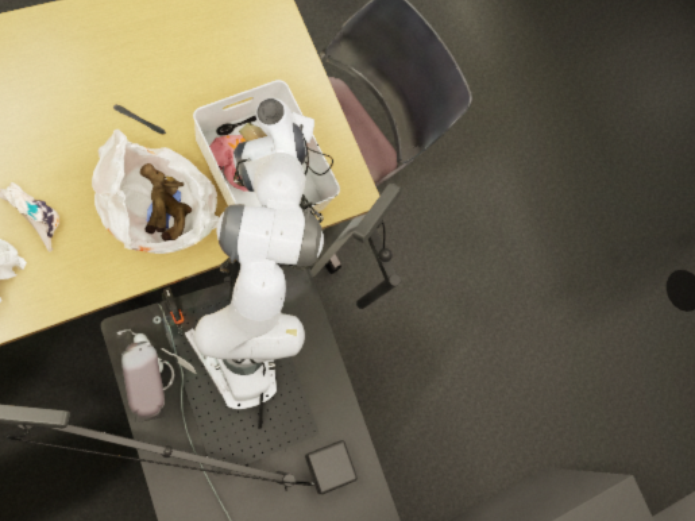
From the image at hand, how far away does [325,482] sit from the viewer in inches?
79.68

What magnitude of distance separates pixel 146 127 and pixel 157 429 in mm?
860

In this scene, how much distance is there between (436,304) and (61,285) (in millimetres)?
1757

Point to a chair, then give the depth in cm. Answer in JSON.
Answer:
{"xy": [377, 34], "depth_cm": 236.4}

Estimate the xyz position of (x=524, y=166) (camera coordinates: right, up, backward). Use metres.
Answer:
(0.861, 0.457, -3.587)

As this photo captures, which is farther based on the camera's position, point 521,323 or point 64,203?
point 521,323

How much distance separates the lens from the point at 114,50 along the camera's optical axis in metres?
2.206

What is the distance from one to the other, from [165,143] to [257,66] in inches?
15.02

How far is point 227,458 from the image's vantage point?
202.1 cm

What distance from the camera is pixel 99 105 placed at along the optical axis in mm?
2158

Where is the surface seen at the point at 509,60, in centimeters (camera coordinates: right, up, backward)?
(81.7, 101.0, -370.5)

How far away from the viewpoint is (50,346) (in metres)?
2.931

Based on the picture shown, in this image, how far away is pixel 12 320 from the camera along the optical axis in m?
1.975

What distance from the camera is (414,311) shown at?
3297 millimetres

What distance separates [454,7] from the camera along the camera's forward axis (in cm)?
370.1

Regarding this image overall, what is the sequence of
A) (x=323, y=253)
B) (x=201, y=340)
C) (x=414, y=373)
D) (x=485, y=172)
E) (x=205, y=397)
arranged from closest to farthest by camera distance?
(x=201, y=340), (x=205, y=397), (x=323, y=253), (x=414, y=373), (x=485, y=172)

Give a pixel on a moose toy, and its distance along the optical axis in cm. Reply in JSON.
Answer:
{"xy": [159, 207], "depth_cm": 204.5}

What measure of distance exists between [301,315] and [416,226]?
52.07 inches
